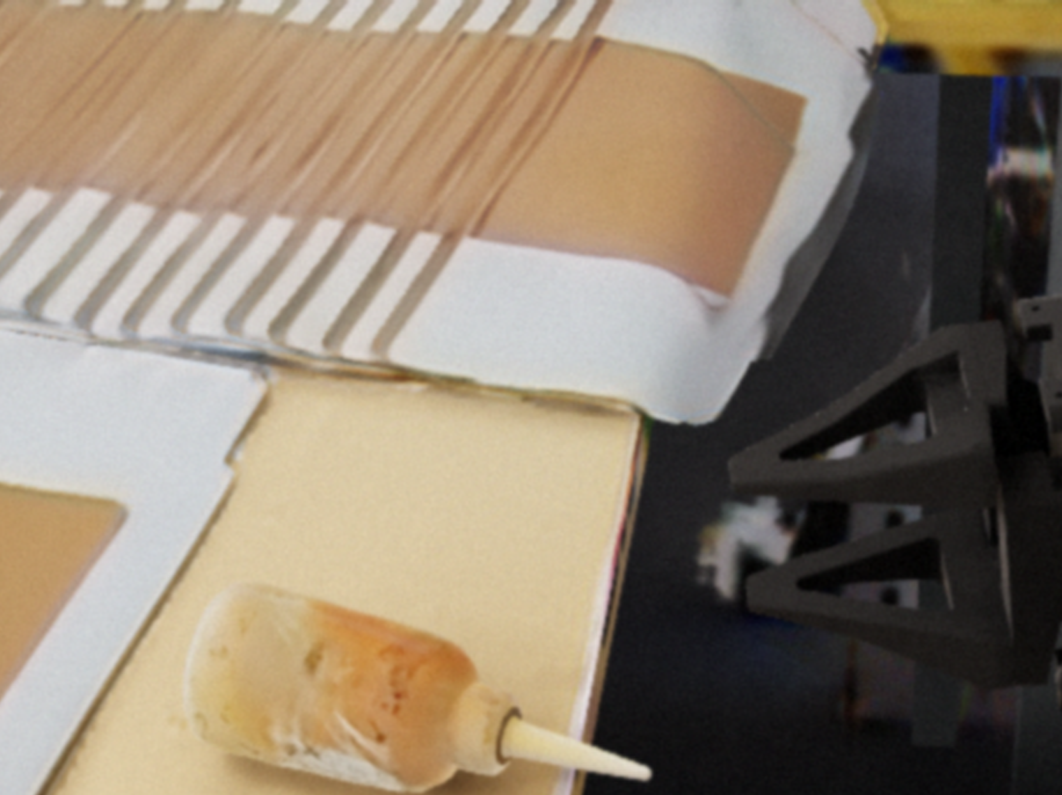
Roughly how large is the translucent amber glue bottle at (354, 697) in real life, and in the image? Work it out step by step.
True size ≈ 10.2 cm
Edges: (188, 651), (461, 727)
Apparent size = √((461 - 188)² + (727 - 651)²) = 283 px
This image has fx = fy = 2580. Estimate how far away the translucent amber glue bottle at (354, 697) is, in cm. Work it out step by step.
Depth = focal length · true size / apparent size = 2580 · 10.2 / 283 = 93.0 cm
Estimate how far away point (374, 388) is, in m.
1.15
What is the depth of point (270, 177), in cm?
129.0
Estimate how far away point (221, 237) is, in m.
1.24
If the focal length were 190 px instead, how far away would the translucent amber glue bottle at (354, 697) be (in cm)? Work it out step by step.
Depth = focal length · true size / apparent size = 190 · 10.2 / 283 = 6.8 cm
